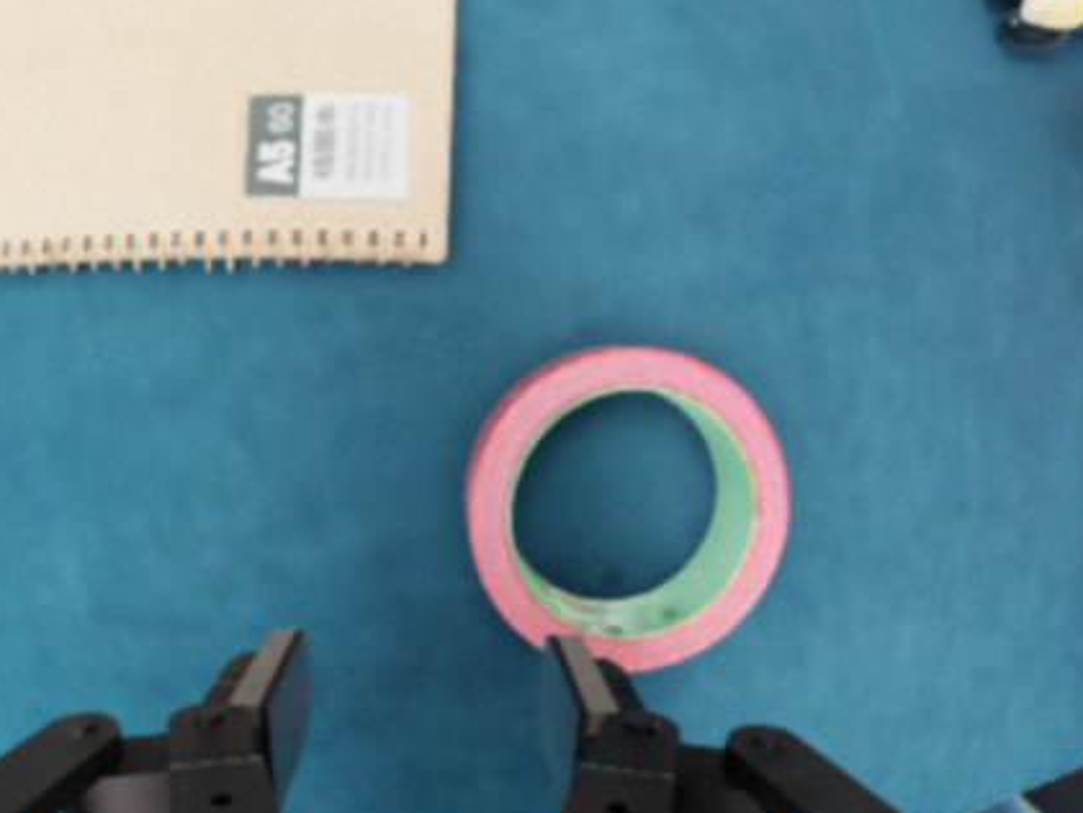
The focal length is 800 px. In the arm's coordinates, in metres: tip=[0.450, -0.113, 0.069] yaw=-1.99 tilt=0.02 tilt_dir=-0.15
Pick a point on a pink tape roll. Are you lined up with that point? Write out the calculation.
Pink tape roll: at (755, 508)
Spot straight below the gripper: (432, 534)
Offset right in the image ≈ 0.102 m
Offset up in the image ≈ 0.018 m
Image right, in the arm's axes = (cos(yaw), sin(yaw)) = (cos(-1.99), sin(-1.99)) = (-0.407, -0.913)
Image up, in the arm's axes = (-sin(yaw), cos(yaw)) = (0.913, -0.407)
Move = offset right · image right + offset up · image up = 0.102 · (-0.407, -0.913) + 0.018 · (0.913, -0.407) = (-0.025, -0.100) m
Goal = tip + move = (0.450, -0.113) + (-0.025, -0.100) = (0.425, -0.213) m
Distance to move = √((-0.025)² + (-0.100)²) = 0.103 m
Lined up (within 0.02 m)? 0.103 ≥ 0.02, so no
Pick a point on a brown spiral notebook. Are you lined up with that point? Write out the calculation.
Brown spiral notebook: at (232, 88)
Spot straight below the gripper: (432, 534)
Offset right in the image ≈ -0.071 m
Offset up in the image ≈ 0.157 m
Image right, in the arm's axes = (cos(yaw), sin(yaw)) = (cos(-1.99), sin(-1.99)) = (-0.407, -0.913)
Image up, in the arm's axes = (-sin(yaw), cos(yaw)) = (0.913, -0.407)
Move = offset right · image right + offset up · image up = -0.071 · (-0.407, -0.913) + 0.157 · (0.913, -0.407) = (0.172, 0.001) m
Goal = tip + move = (0.450, -0.113) + (0.172, 0.001) = (0.622, -0.112) m
Distance to move = √(0.172² + 0.001²) = 0.172 m
Lined up (within 0.02 m)? 0.172 ≥ 0.02, so no
